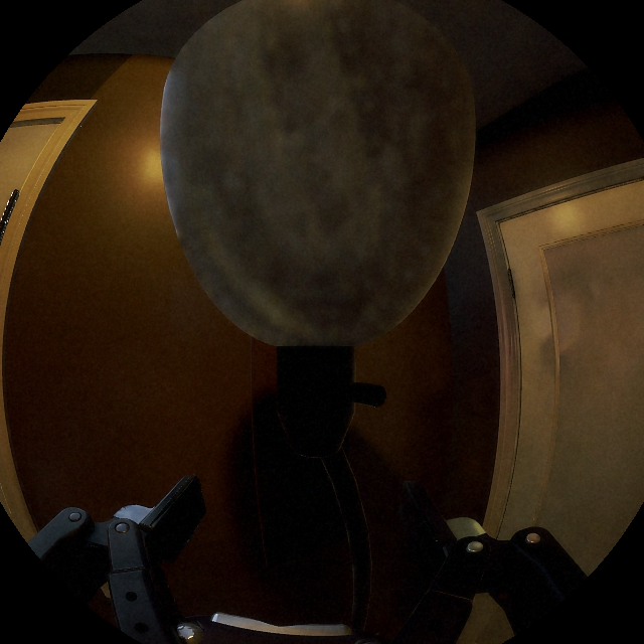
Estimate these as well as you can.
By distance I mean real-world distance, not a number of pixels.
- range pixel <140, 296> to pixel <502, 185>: 1.019 meters
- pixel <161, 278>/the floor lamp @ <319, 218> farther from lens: Pixel <161, 278>
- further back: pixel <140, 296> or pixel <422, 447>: Pixel <422, 447>
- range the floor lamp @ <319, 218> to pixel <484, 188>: 0.927 meters
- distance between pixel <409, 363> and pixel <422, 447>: 0.263 meters
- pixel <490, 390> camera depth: 0.650 meters
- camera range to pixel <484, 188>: 0.673 meters
